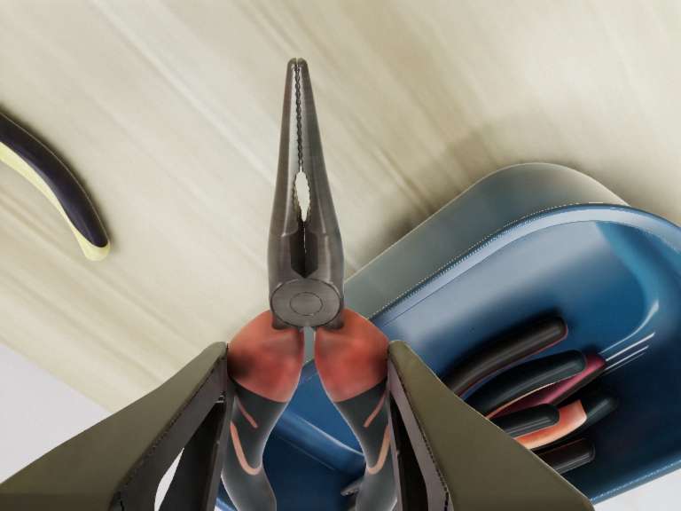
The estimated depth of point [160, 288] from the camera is 27.8 centimeters.
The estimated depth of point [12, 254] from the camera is 26.7 centimeters.
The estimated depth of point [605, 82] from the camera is 21.5 centimeters.
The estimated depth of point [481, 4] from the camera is 19.9 centimeters.
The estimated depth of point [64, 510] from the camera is 7.5 centimeters.
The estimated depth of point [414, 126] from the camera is 22.6 centimeters.
